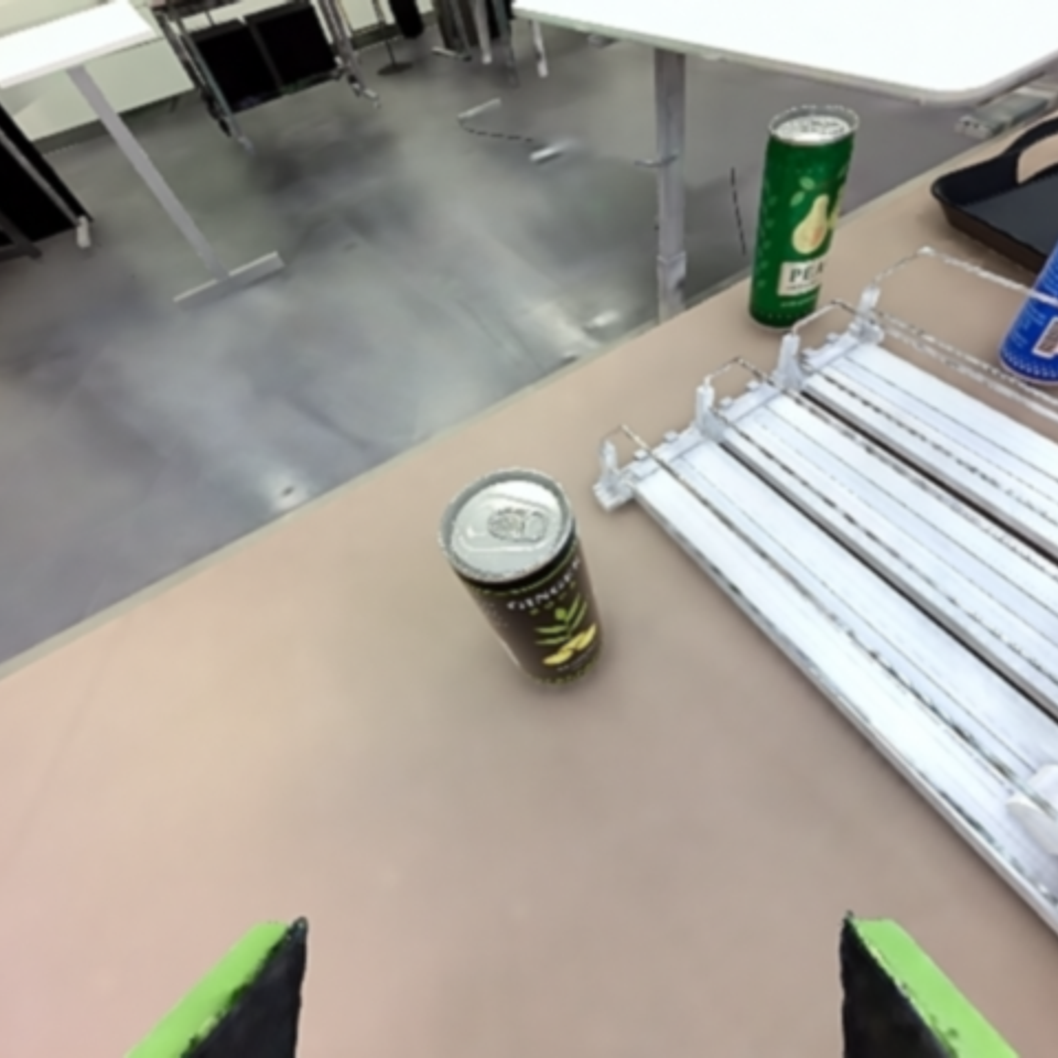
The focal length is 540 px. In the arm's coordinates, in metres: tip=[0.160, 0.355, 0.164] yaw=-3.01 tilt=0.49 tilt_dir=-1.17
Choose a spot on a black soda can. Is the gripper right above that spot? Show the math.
Black soda can: pixel (538, 560)
Where the gripper would land: (635, 932)
Error right in the image ~ -0.023 m
Error up in the image ~ 0.111 m
Image right, in the arm's axes = (cos(yaw), sin(yaw)) = (cos(-3.01), sin(-3.01)) = (-0.991, -0.131)
Image up, in the arm's axes = (-sin(yaw), cos(yaw)) = (0.131, -0.991)
Move = error right * image right + error up * image up = -0.023 * (-0.991, -0.131) + 0.111 * (0.131, -0.991) = (0.037, -0.107) m
Target = tip + move = (0.160, 0.355) + (0.037, -0.107) = (0.197, 0.248) m
Length of the move = sqrt(0.037**2 + (-0.107)**2) = 0.113 m
Lined up (within 0.02 m)? 0.113 >= 0.02, so no
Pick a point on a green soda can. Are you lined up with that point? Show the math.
Green soda can: pixel (796, 188)
Where the gripper would land: (635, 932)
Error right in the image ~ 0.127 m
Error up in the image ~ 0.379 m
Image right, in the arm's axes = (cos(yaw), sin(yaw)) = (cos(-3.01), sin(-3.01)) = (-0.991, -0.131)
Image up, in the arm's axes = (-sin(yaw), cos(yaw)) = (0.131, -0.991)
Move = error right * image right + error up * image up = 0.127 * (-0.991, -0.131) + 0.379 * (0.131, -0.991) = (-0.076, -0.392) m
Target = tip + move = (0.160, 0.355) + (-0.076, -0.392) = (0.084, -0.037) m
Length of the move = sqrt((-0.076)**2 + (-0.392)**2) = 0.399 m
Lined up (within 0.02 m)? 0.399 >= 0.02, so no
